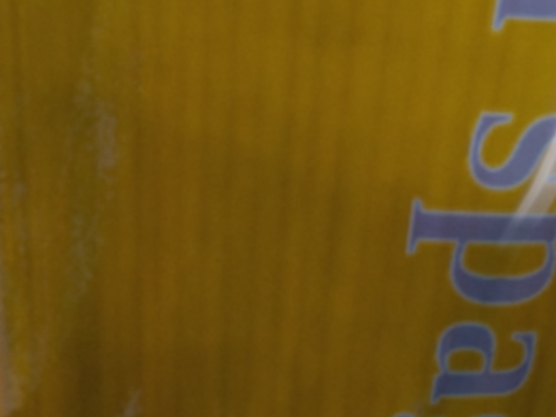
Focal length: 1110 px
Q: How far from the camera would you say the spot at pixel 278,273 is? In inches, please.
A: 2.8
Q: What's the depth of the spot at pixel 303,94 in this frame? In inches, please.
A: 2.5
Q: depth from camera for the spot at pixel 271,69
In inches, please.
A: 2.5
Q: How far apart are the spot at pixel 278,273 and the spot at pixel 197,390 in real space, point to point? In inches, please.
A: 0.4
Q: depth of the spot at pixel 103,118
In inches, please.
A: 2.7
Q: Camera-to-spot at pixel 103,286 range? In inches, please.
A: 2.9
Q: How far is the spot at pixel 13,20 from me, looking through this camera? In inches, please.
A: 2.7
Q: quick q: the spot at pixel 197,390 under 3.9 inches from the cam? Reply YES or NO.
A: YES
